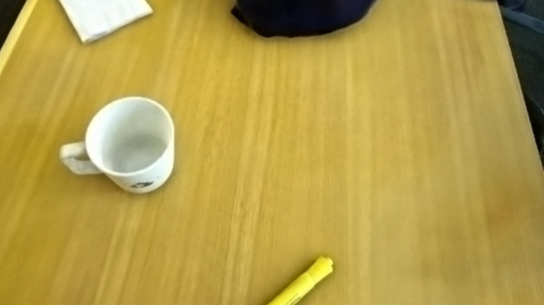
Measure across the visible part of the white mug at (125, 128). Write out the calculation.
Real size ≈ 9.6 cm
Edge pixels: (109, 177), (137, 96)
Apparent size = √((137 - 109)² + (177 - 96)²) = 86 px
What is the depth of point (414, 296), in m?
0.458
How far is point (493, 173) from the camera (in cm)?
53.4
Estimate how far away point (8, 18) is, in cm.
161.8
